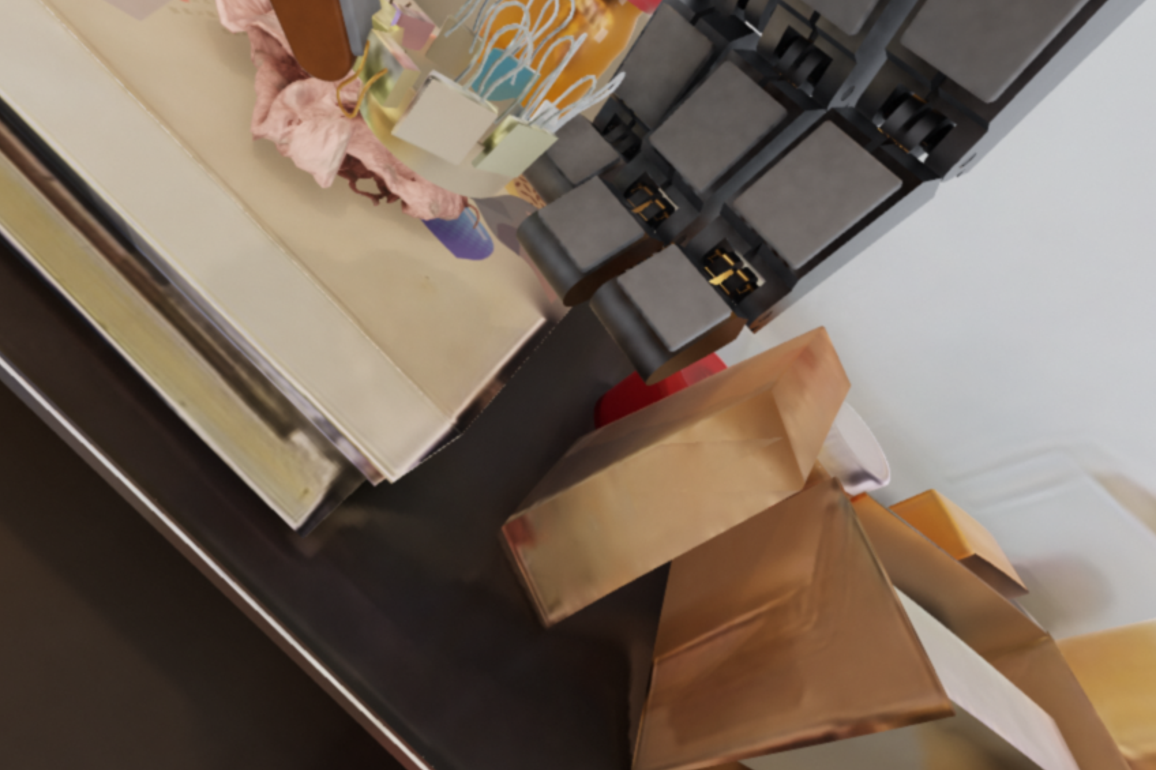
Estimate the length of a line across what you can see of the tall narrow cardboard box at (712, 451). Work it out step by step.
Actual size ~ 18.0 cm
Edges: (515, 558), (847, 378)
Size in the image = sqrt((847 - 515)**2 + (558 - 378)**2) = 378 px
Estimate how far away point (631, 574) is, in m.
0.225
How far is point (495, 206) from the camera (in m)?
0.319
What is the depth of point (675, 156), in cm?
16.4
